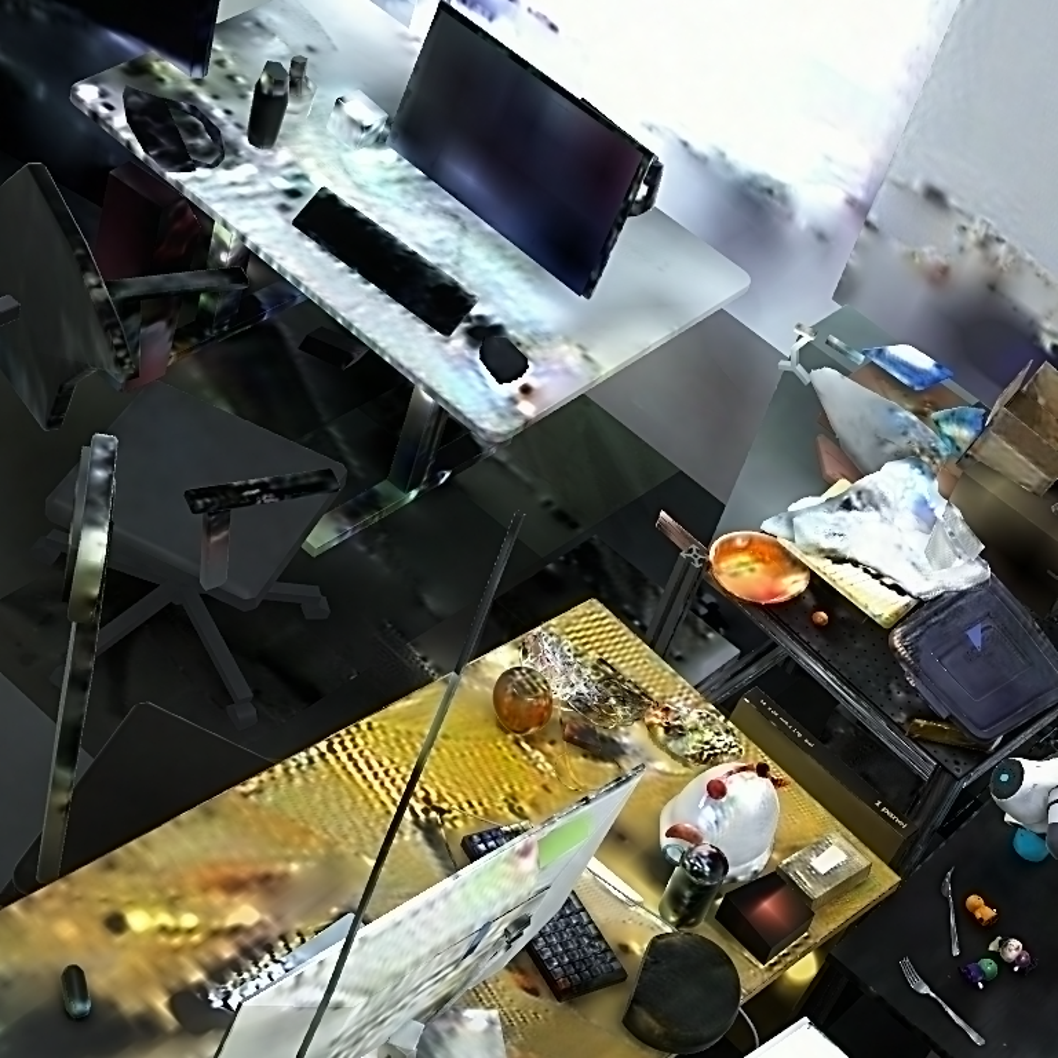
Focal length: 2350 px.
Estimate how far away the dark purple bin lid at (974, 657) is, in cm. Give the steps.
Actual size ≈ 27.6 cm
Opposite edges: (931, 599), (1023, 721)
Size in pixels = √((1023 − 931)² + (721 − 599)²) = 153 px
Depth = focal length × actual size / size in pixels = 2350 × 27.6 / 153 = 423.9 cm
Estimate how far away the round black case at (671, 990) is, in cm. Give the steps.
Actual size ≈ 16.6 cm
Opposite edges: (635, 978), (738, 1012)
Size in pixels = √((738 − 635)² + (1012 − 978)²) = 108 px
Depth = focal length × actual size / size in pixels = 2350 × 16.6 / 108 = 361.2 cm
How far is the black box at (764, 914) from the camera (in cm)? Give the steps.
Actual size ≈ 12.3 cm
Opposite edges: (738, 887), (791, 943)
Size in pixels = √((791 − 738)² + (943 − 887)²) = 77 px
Depth = focal length × actual size / size in pixels = 2350 × 12.3 / 77 = 375.4 cm
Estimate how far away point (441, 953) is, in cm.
318.0
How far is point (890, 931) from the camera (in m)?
3.933
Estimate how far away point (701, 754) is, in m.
4.038
